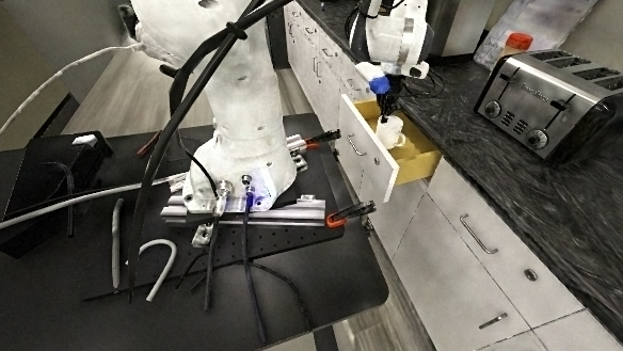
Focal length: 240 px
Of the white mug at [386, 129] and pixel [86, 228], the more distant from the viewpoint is the white mug at [386, 129].
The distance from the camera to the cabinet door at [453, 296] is 753 mm.
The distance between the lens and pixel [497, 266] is 553 mm.
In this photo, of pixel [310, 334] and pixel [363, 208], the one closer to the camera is pixel [363, 208].
